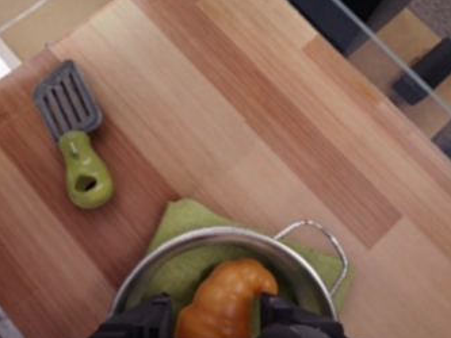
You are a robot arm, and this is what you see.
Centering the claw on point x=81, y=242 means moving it 0.073m left and 0.037m up.
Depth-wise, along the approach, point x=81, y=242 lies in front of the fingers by 0.021m.
